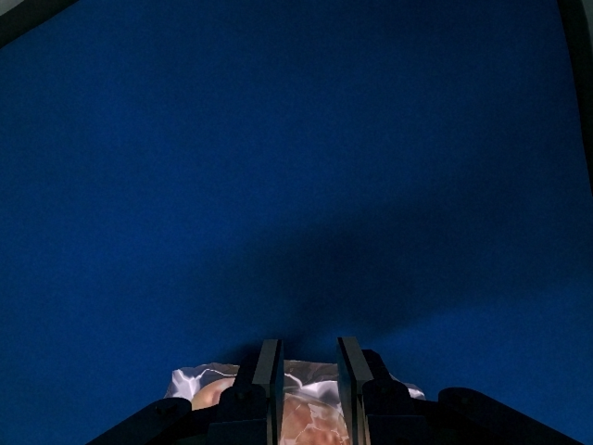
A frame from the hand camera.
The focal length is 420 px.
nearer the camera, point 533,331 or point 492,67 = point 492,67
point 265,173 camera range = 5.6 in
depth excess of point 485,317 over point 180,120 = 1.5 in
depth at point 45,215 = 5.8 in
